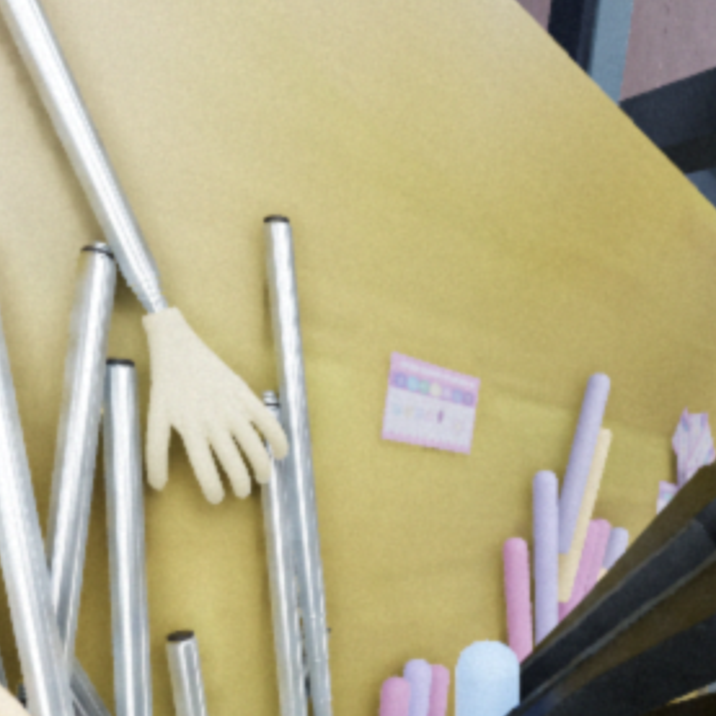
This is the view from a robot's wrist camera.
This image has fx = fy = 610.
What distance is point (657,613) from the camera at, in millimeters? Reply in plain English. It's 89 millimetres away.
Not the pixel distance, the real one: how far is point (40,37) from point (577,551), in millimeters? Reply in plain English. ~308 millimetres
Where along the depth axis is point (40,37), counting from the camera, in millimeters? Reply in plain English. Around 189 millimetres.
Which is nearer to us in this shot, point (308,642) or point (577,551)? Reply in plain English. Closer: point (308,642)
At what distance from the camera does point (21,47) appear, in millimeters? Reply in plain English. About 190 millimetres.
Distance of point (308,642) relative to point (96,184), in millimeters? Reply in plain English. approx 157 millimetres
